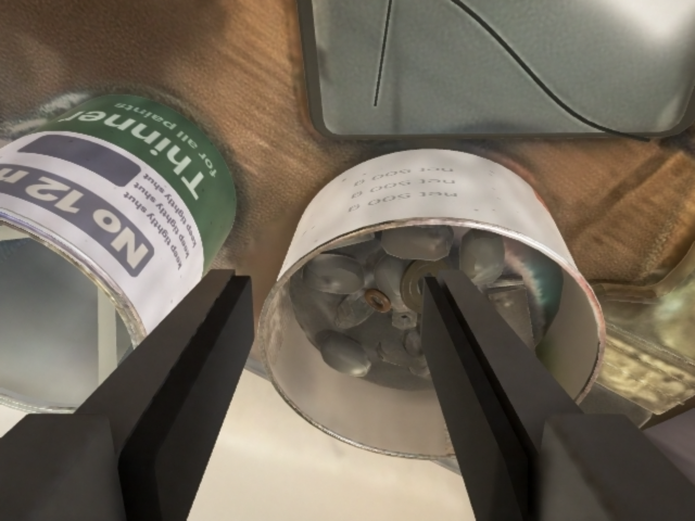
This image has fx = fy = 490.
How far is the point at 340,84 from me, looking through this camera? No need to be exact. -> approx. 21 cm
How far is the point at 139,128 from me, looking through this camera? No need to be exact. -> approx. 21 cm
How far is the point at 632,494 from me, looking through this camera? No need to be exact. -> approx. 3 cm
